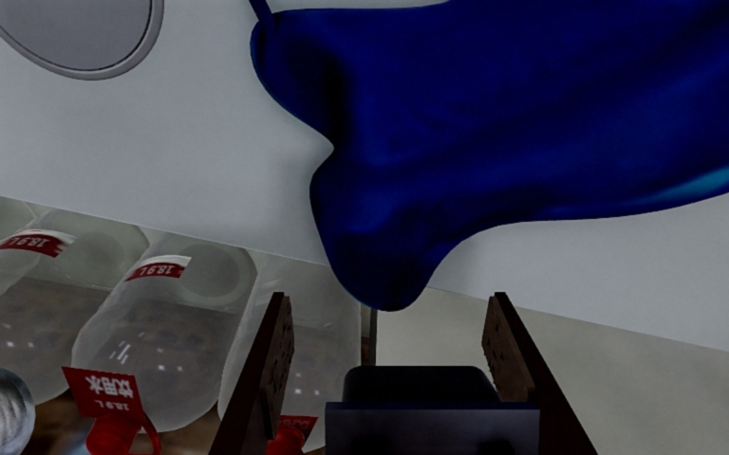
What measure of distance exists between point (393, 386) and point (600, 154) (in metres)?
0.116

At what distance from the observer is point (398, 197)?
0.155m

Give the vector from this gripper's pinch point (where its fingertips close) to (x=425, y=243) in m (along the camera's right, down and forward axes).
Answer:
(0.014, -0.027, 0.009)

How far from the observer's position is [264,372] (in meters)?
0.114

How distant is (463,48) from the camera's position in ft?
0.444

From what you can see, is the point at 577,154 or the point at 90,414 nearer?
the point at 577,154

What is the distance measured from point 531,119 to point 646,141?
0.121ft

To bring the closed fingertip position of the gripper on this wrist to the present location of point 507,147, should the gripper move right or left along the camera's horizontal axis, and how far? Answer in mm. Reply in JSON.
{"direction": "right", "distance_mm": 39}

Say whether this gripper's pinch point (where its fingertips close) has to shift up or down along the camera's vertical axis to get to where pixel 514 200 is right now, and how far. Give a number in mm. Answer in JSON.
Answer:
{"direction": "up", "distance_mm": 42}

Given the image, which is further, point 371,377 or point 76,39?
point 76,39

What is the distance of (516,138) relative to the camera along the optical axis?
141 mm

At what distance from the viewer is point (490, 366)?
0.143 m

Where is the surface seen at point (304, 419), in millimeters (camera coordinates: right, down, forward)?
(-104, 331, 730)

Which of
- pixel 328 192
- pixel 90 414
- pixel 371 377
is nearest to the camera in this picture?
pixel 371 377

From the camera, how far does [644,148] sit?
0.450 feet

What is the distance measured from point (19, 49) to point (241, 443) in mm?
155

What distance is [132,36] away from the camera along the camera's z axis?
0.482ft

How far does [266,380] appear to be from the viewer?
0.367 ft

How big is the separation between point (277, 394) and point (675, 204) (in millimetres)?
146

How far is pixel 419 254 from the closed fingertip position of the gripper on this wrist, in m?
0.027

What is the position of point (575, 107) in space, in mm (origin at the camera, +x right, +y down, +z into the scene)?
(69, -39, 138)

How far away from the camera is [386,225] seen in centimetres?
16.4

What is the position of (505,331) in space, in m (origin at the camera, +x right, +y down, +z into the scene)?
(0.043, 0.031, 0.128)

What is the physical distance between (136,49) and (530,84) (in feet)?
0.449

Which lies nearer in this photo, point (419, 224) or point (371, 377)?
point (371, 377)

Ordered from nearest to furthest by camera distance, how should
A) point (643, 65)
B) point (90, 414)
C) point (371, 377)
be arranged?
1. point (371, 377)
2. point (643, 65)
3. point (90, 414)

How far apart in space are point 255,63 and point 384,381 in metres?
0.126
